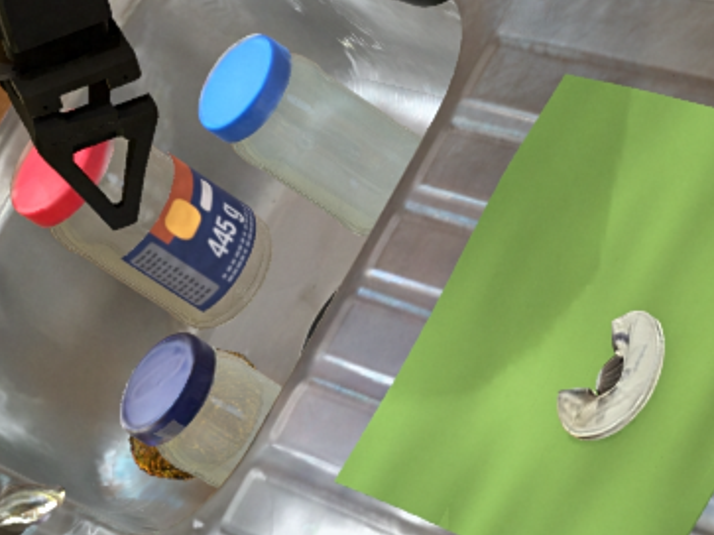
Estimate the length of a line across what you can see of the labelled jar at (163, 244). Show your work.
Physical size ≈ 7.4 cm
Opposite edges: (133, 289), (207, 179)
Size in the image = √((207 - 133)² + (289 - 179)²) = 133 px
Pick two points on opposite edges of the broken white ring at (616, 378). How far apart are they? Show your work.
Physical size ≈ 6.9 cm
Opposite edges: (573, 436), (659, 322)
Size in the image = √((659 - 573)² + (436 - 322)²) = 143 px
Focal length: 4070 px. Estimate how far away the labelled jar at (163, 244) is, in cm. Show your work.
Distance from the camera = focal length × physical size / size in the image = 4070 × 7.4 / 133 = 226.5 cm
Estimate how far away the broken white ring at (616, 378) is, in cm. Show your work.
Distance from the camera = focal length × physical size / size in the image = 4070 × 6.9 / 143 = 196.4 cm
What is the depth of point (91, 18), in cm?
214.7
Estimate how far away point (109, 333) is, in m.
2.625
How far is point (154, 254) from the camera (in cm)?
222.4
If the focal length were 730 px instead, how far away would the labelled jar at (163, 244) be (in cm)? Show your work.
Distance from the camera = focal length × physical size / size in the image = 730 × 7.4 / 133 = 40.6 cm
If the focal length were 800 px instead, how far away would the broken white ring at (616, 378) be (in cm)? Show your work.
Distance from the camera = focal length × physical size / size in the image = 800 × 6.9 / 143 = 38.6 cm
